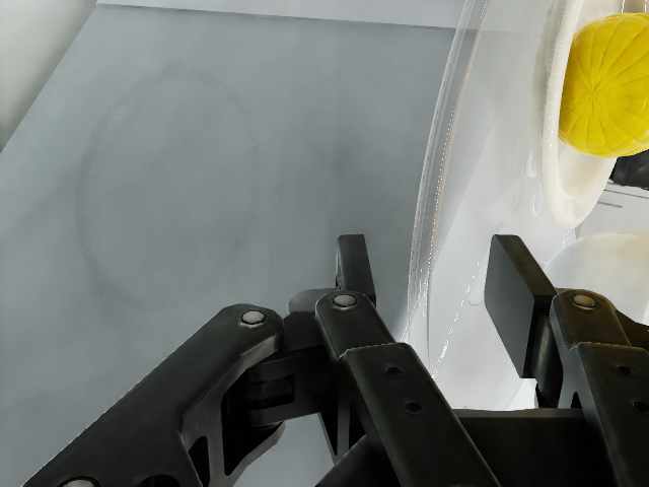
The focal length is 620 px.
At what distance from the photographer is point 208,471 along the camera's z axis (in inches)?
4.07

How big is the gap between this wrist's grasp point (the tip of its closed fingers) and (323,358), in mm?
60

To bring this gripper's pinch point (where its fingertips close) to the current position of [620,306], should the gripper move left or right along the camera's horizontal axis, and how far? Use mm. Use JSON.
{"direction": "right", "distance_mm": 86}

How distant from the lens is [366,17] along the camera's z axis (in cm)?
25.5

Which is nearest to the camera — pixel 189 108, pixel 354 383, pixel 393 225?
pixel 354 383

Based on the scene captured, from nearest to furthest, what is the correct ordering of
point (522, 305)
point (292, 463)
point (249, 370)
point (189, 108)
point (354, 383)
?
point (354, 383) < point (249, 370) < point (522, 305) < point (292, 463) < point (189, 108)

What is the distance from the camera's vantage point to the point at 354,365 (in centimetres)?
9.7

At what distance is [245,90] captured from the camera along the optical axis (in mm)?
267

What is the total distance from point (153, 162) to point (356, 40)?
10.1cm

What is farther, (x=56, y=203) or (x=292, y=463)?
(x=56, y=203)

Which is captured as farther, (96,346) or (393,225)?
(96,346)

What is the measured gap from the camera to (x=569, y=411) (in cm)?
9.8

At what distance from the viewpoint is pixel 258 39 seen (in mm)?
278

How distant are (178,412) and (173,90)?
0.724 feet

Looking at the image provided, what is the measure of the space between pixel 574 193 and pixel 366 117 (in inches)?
4.16

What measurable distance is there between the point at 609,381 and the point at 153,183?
8.36 inches

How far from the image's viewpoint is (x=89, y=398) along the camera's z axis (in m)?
0.228

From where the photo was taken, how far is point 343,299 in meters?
0.123

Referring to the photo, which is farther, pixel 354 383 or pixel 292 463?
pixel 292 463

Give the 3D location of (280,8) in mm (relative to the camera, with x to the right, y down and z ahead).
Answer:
(-20, -106, 278)

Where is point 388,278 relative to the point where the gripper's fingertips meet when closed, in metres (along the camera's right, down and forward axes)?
(-0.006, 0.006, 0.031)

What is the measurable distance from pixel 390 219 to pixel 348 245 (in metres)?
0.058

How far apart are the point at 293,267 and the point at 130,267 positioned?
0.074 metres

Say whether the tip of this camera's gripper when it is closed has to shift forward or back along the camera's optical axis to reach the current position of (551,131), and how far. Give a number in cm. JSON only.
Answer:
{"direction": "forward", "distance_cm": 2.3}

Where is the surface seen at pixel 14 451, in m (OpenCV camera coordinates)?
(-0.116, 0.078, 0.231)

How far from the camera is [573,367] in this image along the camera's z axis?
0.104 meters

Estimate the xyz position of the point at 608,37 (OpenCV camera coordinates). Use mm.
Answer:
(89, -65, 193)
